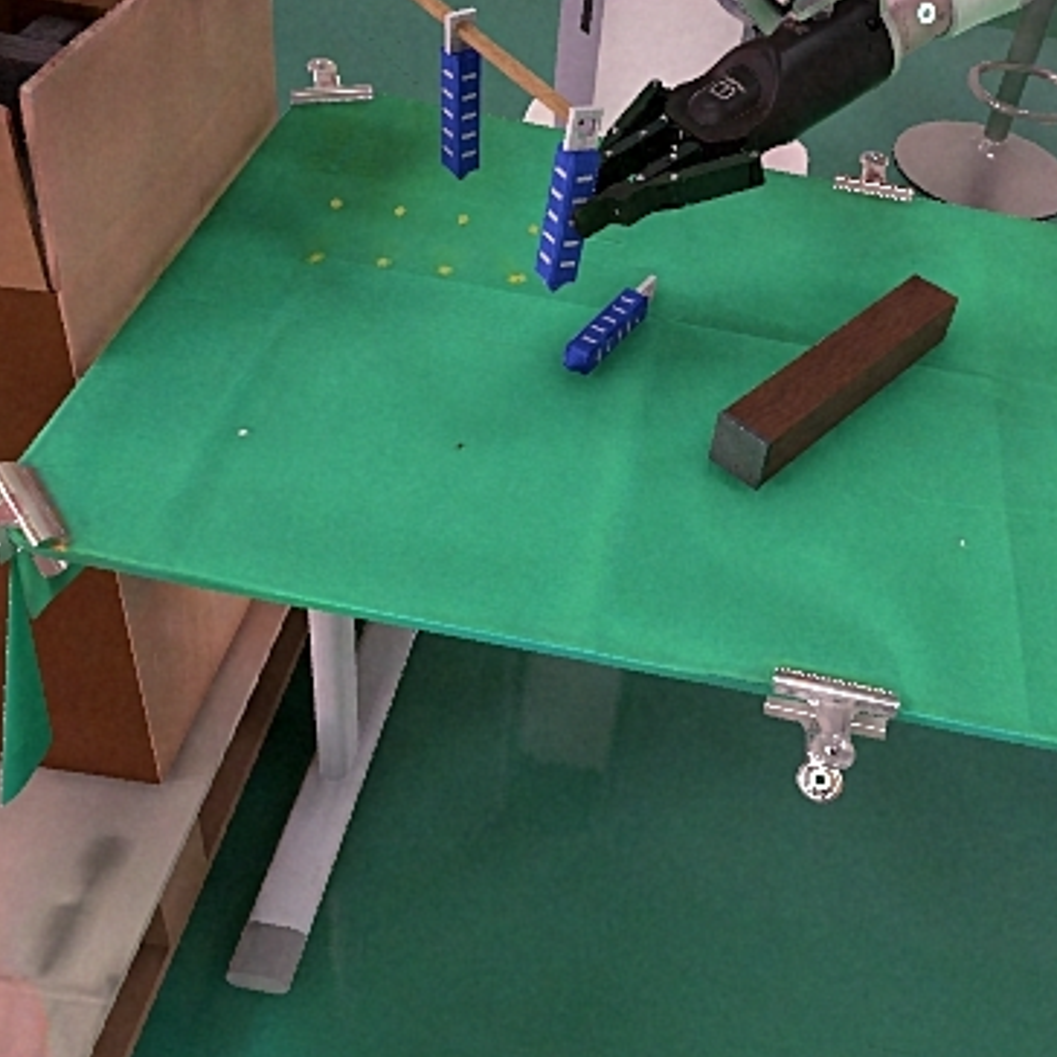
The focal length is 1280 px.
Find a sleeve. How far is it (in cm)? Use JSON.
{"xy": [843, 387], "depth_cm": 90.7}
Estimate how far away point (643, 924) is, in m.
1.343
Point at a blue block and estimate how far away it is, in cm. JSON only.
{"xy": [573, 164], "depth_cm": 77.0}
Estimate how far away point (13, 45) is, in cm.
107.9
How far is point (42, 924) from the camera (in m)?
1.087
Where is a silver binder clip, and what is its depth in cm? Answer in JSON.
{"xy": [30, 503], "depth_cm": 76.6}
